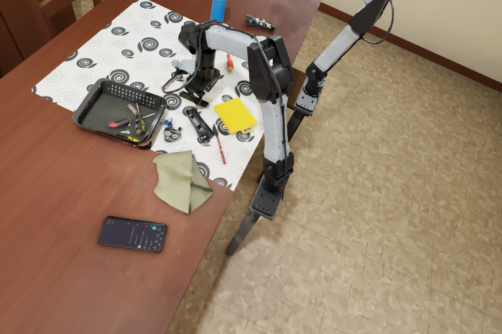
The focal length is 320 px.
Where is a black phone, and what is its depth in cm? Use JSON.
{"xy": [129, 234], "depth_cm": 83.2}
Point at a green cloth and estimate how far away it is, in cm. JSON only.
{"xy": [173, 188], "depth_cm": 92.8}
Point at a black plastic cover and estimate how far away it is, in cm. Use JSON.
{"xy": [192, 113], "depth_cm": 108.3}
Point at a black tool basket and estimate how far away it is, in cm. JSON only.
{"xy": [112, 108], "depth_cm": 102.8}
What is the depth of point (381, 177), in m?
2.159
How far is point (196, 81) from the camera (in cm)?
97.5
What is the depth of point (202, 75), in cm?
96.1
